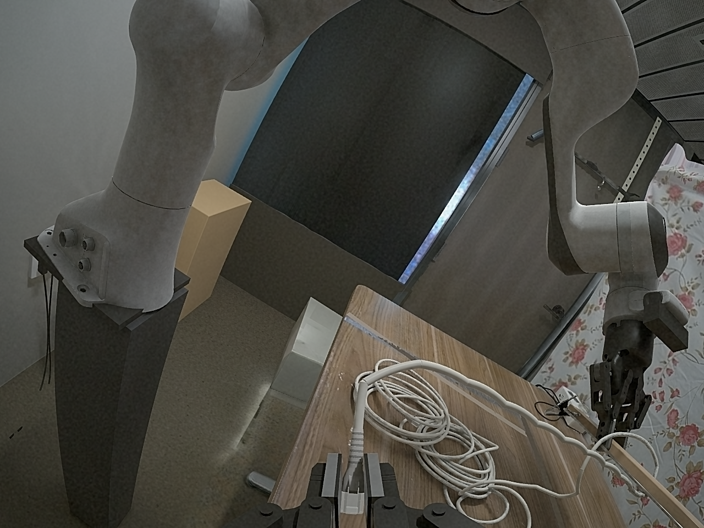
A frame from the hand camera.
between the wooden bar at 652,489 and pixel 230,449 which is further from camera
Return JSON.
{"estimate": "pixel 230,449"}
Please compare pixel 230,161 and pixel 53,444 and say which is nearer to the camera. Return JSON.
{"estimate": "pixel 53,444"}
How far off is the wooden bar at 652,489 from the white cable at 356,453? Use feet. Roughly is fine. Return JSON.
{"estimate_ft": 1}
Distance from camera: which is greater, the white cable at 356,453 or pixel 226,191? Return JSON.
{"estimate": "pixel 226,191"}
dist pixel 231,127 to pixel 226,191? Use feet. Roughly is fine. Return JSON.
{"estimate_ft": 1}
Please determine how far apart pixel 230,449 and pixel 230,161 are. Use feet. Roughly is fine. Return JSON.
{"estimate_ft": 5}
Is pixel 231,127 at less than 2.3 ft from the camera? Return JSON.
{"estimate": false}
